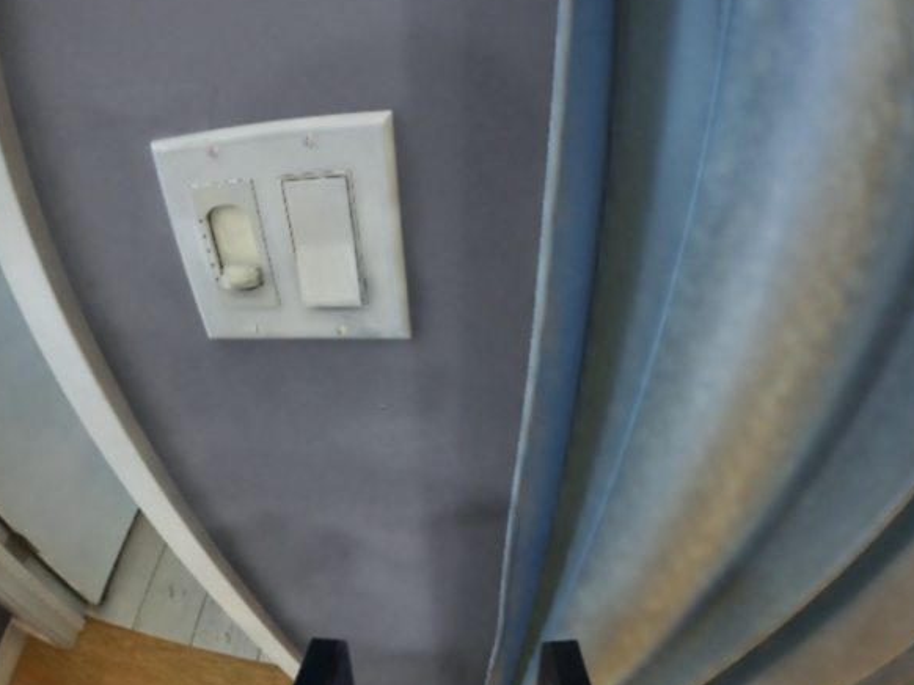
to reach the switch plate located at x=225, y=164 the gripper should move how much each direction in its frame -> It needs 9.9 centimetres to the left, 13.5 centimetres up and 12.5 centimetres forward.
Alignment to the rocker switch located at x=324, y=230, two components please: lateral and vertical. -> Roughly 5.6 centimetres to the left and 10.5 centimetres up.
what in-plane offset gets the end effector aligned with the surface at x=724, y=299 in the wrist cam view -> Shift it 5.3 centimetres to the right and 7.5 centimetres up.
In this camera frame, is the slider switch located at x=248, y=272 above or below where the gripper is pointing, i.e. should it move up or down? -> In the picture, up.
